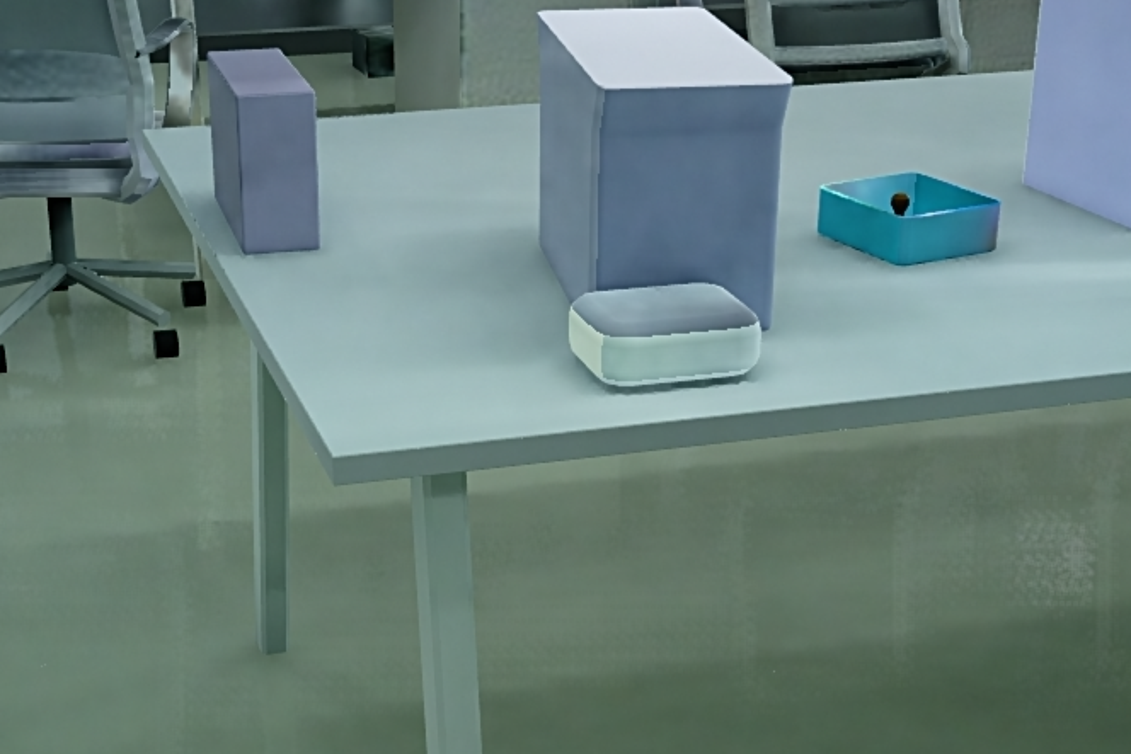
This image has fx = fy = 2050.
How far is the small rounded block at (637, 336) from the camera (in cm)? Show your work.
Actual size ≈ 16.1 cm
Edges: (570, 342), (759, 326)
Size in pixels = √((759 − 570)² + (342 − 326)²) = 190 px
Depth = focal length × actual size / size in pixels = 2050 × 16.1 / 190 = 173.7 cm
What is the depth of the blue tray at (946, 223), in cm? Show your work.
Actual size ≈ 18.5 cm
Edges: (817, 218), (999, 218)
Size in pixels = 999 − 817 = 182 px
Depth = focal length × actual size / size in pixels = 2050 × 18.5 / 182 = 208.4 cm
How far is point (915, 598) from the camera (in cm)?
302.4
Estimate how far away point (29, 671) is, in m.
2.822
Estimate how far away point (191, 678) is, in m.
2.802
